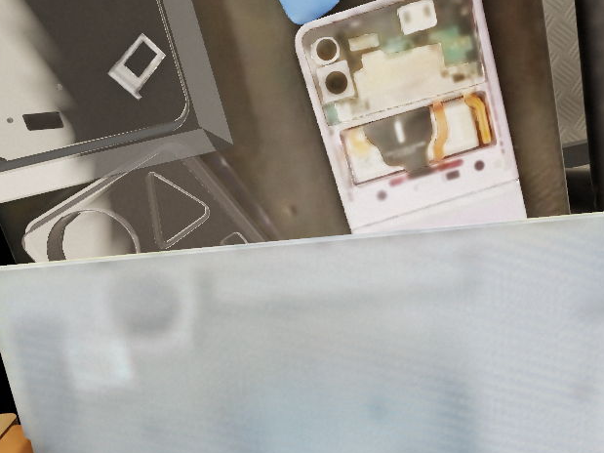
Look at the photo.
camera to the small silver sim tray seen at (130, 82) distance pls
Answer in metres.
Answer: About 0.232 metres.
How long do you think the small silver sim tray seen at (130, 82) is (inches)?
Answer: Somewhere around 0.8 inches.
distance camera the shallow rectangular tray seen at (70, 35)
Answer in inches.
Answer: It's about 9.0 inches away.
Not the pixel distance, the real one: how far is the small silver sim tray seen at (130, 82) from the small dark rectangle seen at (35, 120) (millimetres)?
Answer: I get 41 millimetres.
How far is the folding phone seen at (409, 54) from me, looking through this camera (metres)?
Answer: The depth is 0.229 metres.
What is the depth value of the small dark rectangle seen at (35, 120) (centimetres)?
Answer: The depth is 23.5 centimetres.
